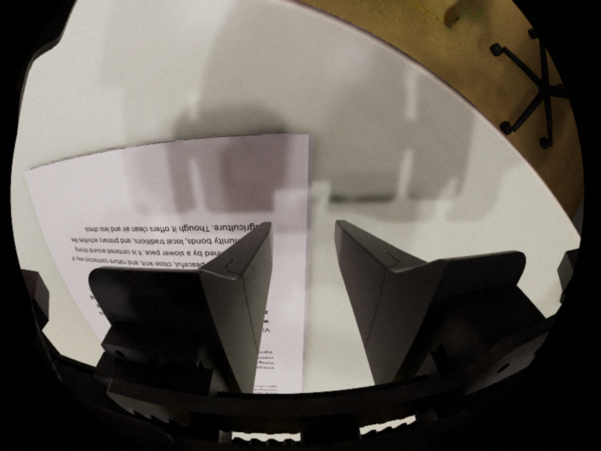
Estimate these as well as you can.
Operator: Report the depth value at the surface at x=246, y=161. (Unit: centimetres)
Robot: 11.7 cm
Operator: Estimate the distance that separates the surface at x=246, y=161 and the white sheet at x=310, y=189. (Unit: centimetres)
Robot: 3.5 cm
Operator: what's the real distance the surface at x=16, y=206 to the surface at x=90, y=113
(Unit: centimetres)
Robot: 13.7 cm
